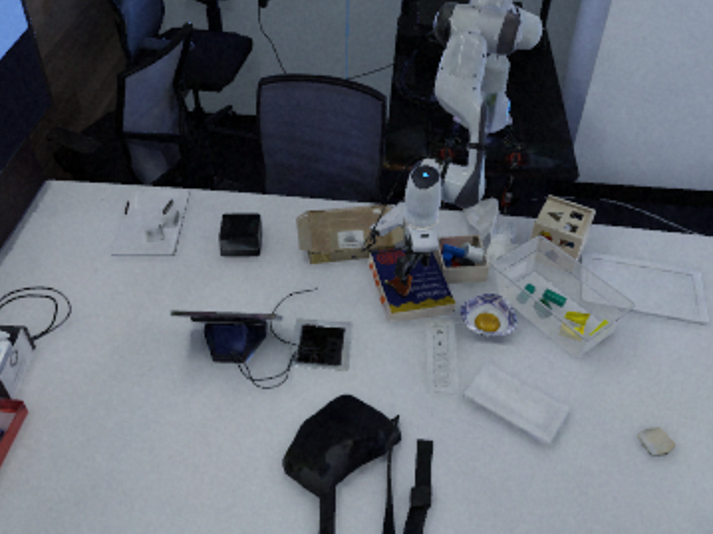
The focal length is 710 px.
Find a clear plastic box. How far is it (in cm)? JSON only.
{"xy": [555, 268], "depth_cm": 202.9}
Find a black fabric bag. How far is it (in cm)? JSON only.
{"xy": [336, 425], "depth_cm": 164.5}
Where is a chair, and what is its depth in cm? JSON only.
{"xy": [145, 42], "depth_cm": 310.9}
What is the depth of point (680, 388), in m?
1.792
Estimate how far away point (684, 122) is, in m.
3.145
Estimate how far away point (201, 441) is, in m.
1.689
